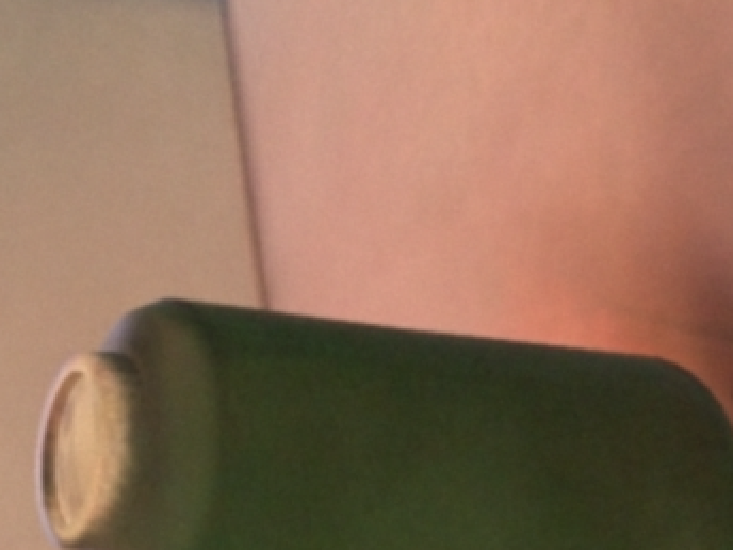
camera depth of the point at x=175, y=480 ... 14 centimeters
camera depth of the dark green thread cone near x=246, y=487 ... 14 centimeters
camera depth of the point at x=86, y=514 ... 14 centimeters
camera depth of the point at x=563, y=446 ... 17 centimeters
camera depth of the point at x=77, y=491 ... 15 centimeters
